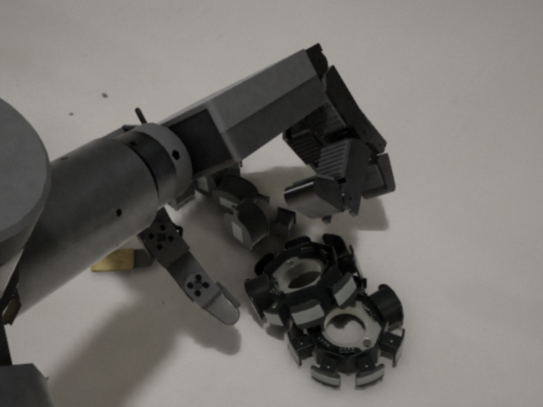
Estimate the distance that separates the spot at pixel 537,198 and the dark grey rounded drum at 248,217. Use cm. Roughly is fine. Return JSON. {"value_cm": 24}
Camera-to-dark grey rounded drum at 248,217 range? Use cm. Roughly is fine. Return JSON. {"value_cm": 58}
What's the distance from my viewpoint to the small dark flanged block at 284,215? Use cm. Roughly is fine. Return JSON. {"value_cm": 60}
If I'm looking through this camera, how far away is the black segmented ring at 327,259? Use cm. Roughly is fine. Return JSON. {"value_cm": 54}
Measured from the camera, is the spot at pixel 41,361 farther than the spot at pixel 120,102? Return JSON. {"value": false}
Depth of the spot at pixel 49,233 from the viewer? Use cm. Roughly is fine. Return JSON. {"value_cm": 30}
The small dark flanged block at 284,215 from the black segmented ring at 327,259, distance? Use cm. Roughly is fine. Return JSON. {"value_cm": 7}
